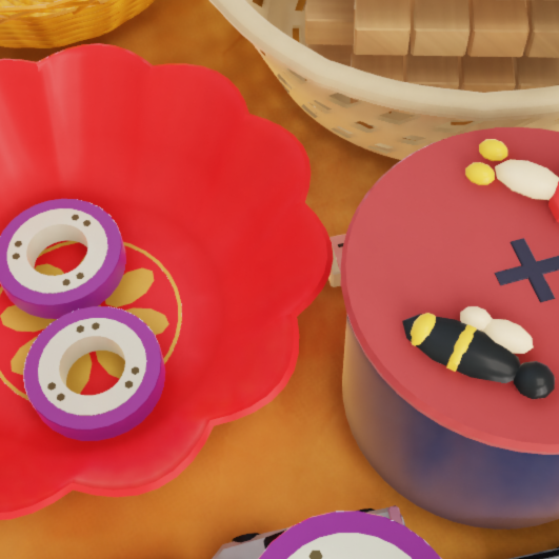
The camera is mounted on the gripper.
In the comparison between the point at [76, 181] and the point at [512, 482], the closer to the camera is the point at [512, 482].
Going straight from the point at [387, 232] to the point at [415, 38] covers 11.7 cm.
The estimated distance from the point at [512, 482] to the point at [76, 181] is 22.2 cm.
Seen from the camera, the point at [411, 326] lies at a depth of 27.2 cm.
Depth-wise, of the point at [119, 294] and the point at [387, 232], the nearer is the point at [387, 232].
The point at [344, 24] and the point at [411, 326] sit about 17.5 cm from each other.
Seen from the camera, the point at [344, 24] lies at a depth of 39.8 cm.
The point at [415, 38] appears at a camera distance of 37.5 cm.
